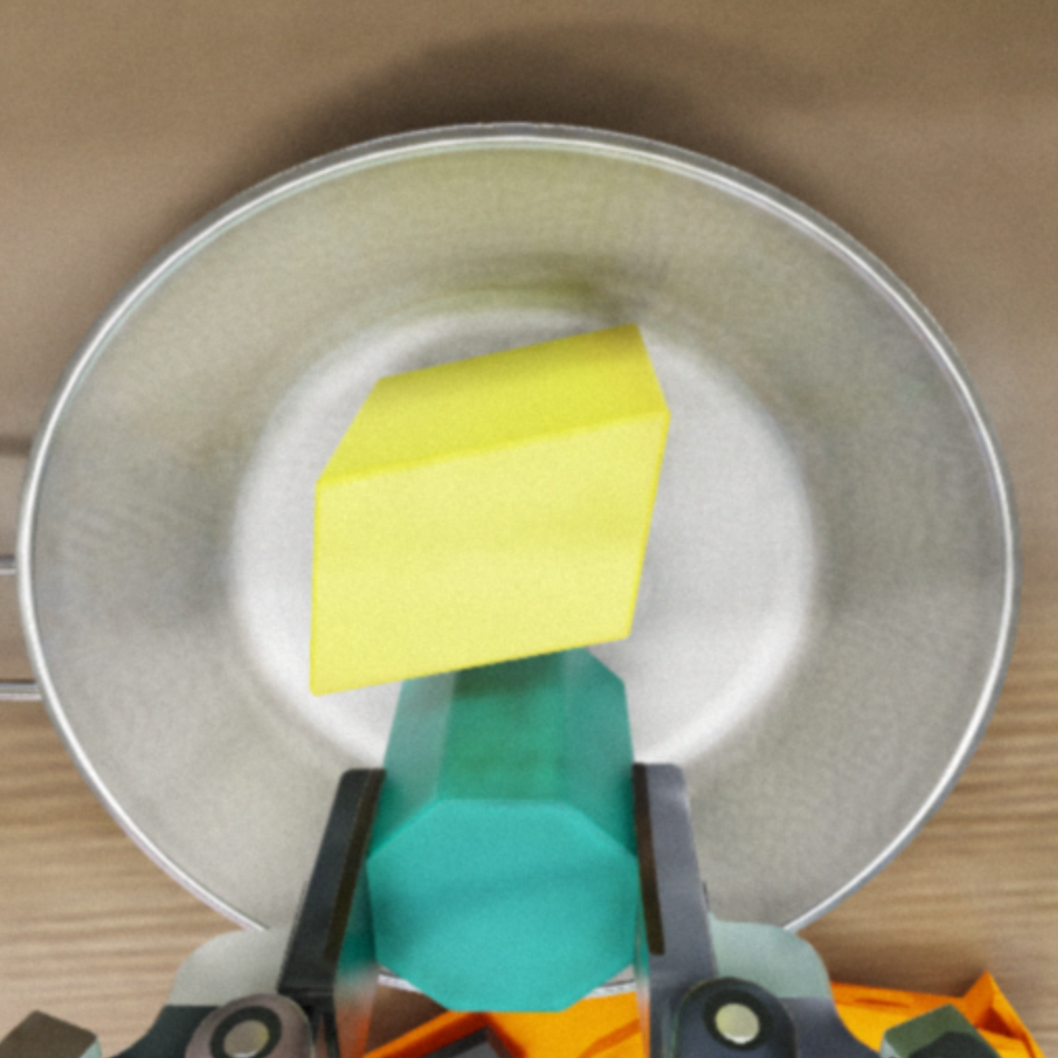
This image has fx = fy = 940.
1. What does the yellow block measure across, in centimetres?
4 cm
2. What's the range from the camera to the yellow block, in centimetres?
10 cm
